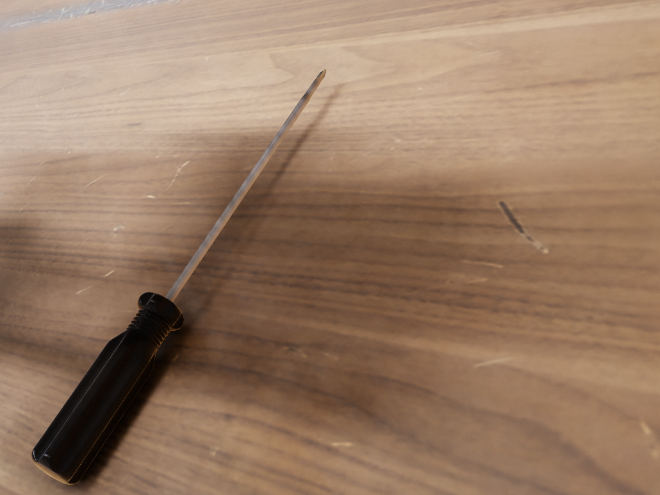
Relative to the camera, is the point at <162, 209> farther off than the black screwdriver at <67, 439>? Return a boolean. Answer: true
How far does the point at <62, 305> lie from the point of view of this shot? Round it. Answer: about 50 centimeters
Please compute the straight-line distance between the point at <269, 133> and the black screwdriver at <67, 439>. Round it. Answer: about 19 centimeters
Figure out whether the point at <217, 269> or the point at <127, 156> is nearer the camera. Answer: the point at <217, 269>
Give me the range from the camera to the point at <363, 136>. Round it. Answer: about 46 centimeters
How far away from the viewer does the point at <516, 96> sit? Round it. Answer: about 42 centimeters
